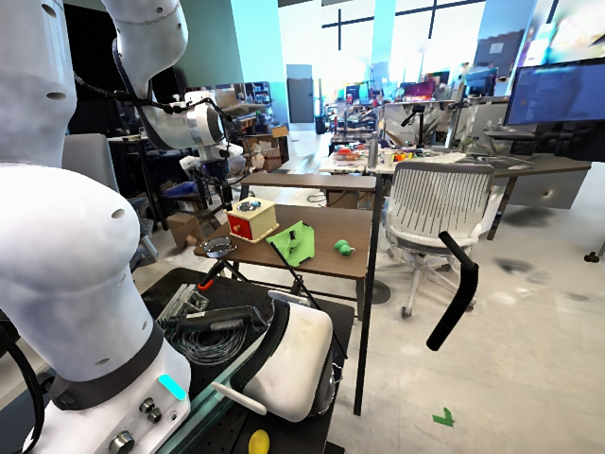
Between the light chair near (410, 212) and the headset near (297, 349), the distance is 107.6 centimeters.
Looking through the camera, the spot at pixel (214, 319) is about 52.1 centimeters away.
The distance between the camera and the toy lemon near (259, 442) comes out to 36.5 centimeters.
